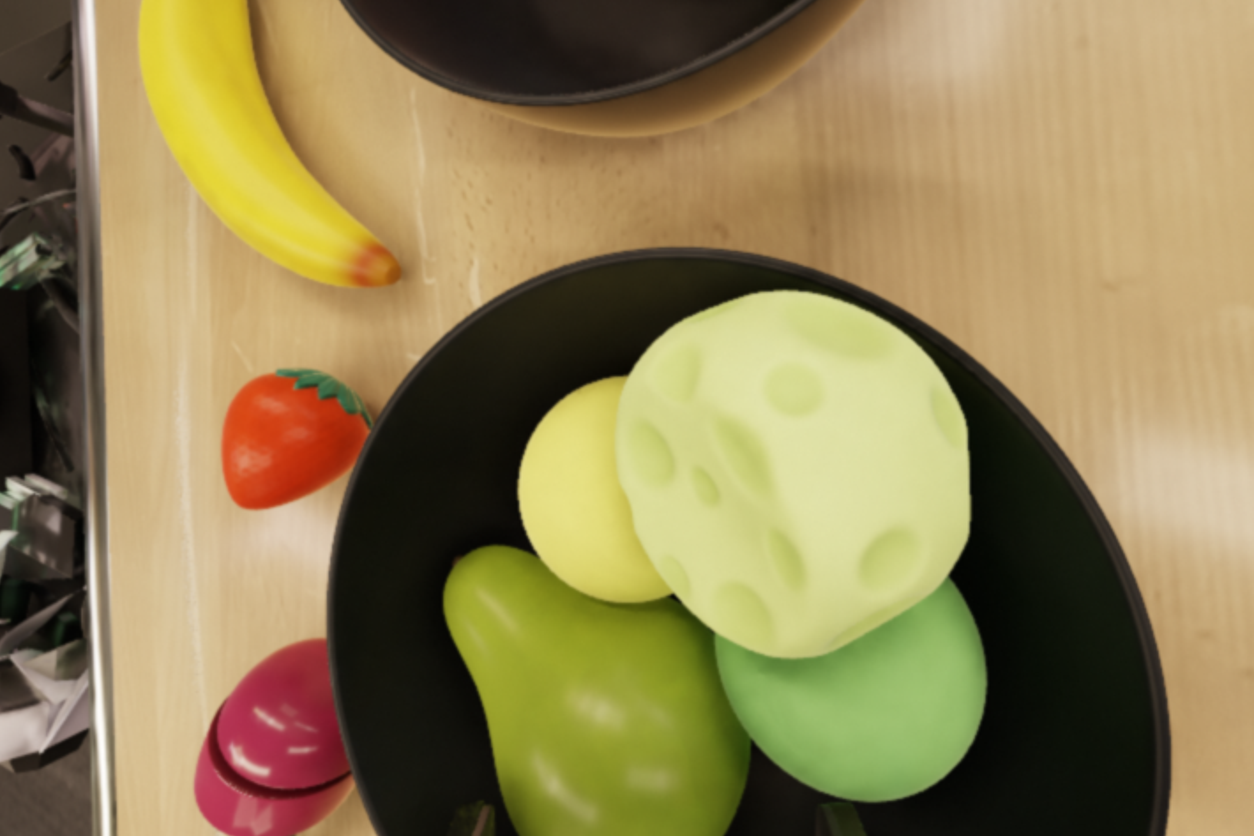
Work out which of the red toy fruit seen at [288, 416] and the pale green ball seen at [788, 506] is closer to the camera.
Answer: pale green ball
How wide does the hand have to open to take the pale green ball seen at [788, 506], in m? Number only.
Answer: 0.062
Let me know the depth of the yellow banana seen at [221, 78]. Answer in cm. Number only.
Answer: 20.1
